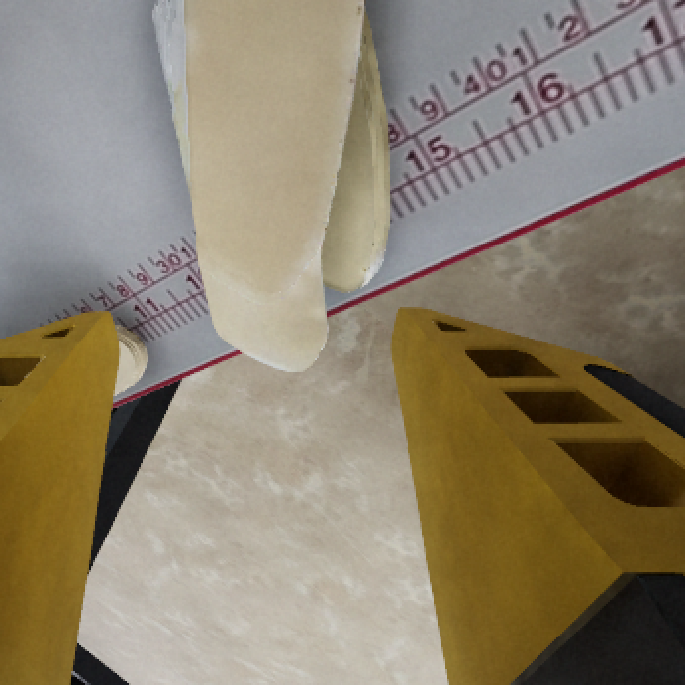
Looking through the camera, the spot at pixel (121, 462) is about 483 mm away.
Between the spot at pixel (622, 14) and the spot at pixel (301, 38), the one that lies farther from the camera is the spot at pixel (622, 14).
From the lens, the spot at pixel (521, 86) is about 95 mm away.
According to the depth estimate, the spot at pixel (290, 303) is 102 mm from the camera.
